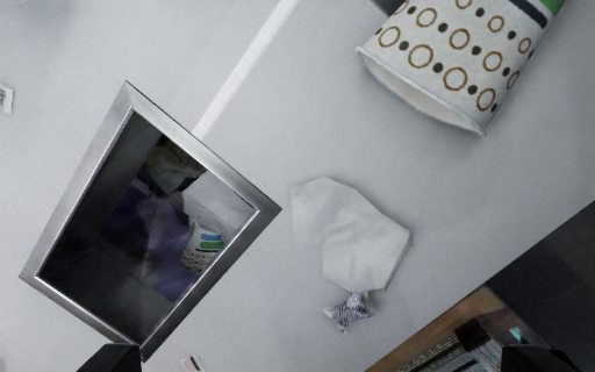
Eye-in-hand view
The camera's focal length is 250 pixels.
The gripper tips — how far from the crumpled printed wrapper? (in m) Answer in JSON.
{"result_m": 0.22}
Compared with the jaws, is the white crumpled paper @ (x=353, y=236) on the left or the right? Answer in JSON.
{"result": "right"}
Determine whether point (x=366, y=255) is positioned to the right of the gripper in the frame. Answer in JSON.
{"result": true}
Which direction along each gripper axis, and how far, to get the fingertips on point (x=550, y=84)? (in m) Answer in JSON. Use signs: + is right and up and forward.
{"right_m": 0.20, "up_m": 0.11, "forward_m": 0.14}
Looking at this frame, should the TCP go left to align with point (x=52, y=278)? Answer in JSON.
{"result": true}
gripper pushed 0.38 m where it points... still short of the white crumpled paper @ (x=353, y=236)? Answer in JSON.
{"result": false}
